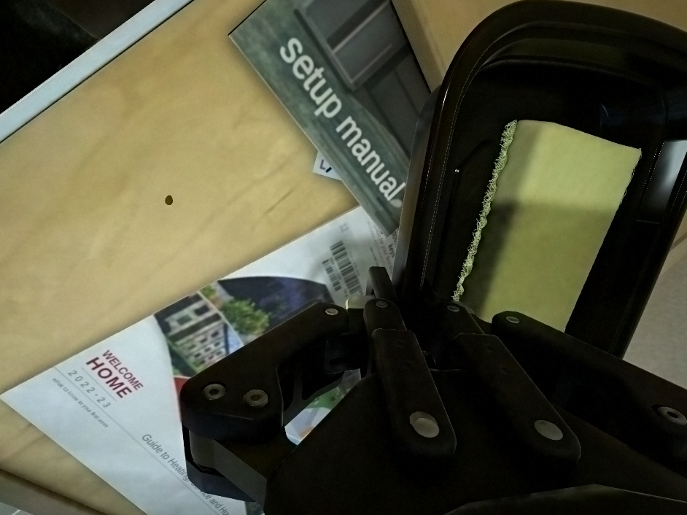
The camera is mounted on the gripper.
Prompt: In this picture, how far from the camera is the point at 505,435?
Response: 7.6 cm

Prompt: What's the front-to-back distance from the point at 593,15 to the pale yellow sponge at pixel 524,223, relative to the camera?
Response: 4.4 cm

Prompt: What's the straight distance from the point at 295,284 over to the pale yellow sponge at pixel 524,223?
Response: 14.6 cm

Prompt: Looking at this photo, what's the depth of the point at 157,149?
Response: 19.6 cm

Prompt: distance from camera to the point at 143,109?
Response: 18.8 cm

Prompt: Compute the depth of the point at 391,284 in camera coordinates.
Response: 14.9 cm

